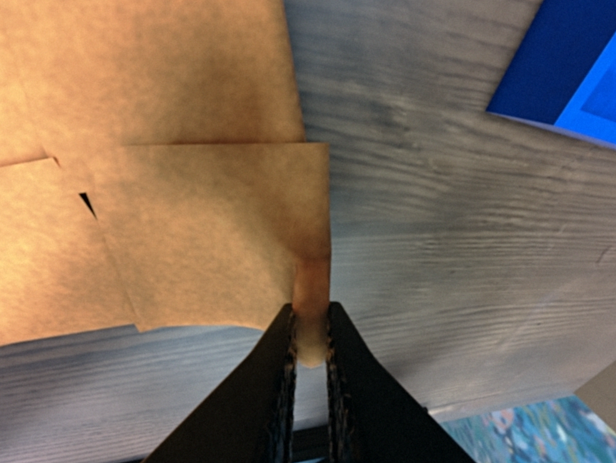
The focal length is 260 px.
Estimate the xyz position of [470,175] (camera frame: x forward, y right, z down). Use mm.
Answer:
(169, 104, -35)

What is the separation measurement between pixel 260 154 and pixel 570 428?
932mm

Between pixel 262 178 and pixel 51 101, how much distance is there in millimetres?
68

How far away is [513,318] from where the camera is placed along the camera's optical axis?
287 mm

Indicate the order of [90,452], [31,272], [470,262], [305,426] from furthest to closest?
[305,426] → [90,452] → [470,262] → [31,272]

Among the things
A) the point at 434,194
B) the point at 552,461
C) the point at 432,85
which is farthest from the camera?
the point at 552,461

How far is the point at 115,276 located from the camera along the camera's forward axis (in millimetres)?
111

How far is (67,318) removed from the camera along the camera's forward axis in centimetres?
12.2

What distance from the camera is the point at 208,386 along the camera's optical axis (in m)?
0.229

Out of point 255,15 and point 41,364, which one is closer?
point 255,15

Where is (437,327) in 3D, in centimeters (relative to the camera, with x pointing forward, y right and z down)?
(26.2, 12.8, 9.6)

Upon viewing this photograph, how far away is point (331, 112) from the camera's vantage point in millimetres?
129

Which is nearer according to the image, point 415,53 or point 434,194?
point 415,53

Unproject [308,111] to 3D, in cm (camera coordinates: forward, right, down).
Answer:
(12.7, 0.0, -5.8)

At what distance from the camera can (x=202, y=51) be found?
0.084 meters

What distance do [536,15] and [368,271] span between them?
0.162 m

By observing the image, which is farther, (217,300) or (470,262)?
(470,262)

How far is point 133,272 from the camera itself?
10.6 centimetres

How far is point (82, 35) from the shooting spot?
0.078 meters

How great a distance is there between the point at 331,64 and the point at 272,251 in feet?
0.289

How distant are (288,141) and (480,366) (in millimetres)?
392

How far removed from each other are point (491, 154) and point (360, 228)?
92 mm

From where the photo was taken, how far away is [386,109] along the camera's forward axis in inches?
5.30
